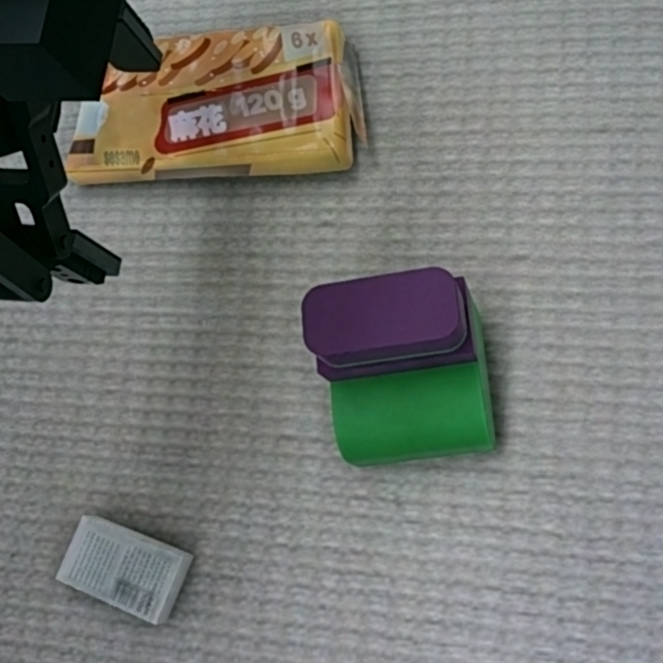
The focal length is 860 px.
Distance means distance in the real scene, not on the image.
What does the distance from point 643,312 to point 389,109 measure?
0.159 meters

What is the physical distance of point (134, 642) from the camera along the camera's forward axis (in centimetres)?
39.5

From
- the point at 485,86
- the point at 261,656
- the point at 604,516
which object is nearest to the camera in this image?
the point at 604,516

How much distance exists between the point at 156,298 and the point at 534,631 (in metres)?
0.236

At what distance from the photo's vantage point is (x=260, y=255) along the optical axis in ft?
1.403

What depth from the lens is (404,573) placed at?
1.218ft

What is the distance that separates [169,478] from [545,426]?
176 millimetres

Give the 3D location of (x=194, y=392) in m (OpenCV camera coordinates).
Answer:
(-0.066, 0.029, 0.419)

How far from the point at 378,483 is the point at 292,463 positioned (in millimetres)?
42

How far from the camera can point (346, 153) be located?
40.9cm

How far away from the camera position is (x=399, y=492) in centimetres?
38.0

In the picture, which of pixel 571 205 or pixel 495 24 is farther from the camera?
pixel 495 24

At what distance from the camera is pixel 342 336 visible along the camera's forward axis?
32.2 centimetres

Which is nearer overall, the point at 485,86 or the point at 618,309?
the point at 618,309

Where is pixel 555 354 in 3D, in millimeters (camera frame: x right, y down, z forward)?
(99, 10, 377)

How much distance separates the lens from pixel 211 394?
416 millimetres

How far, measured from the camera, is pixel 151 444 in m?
0.419

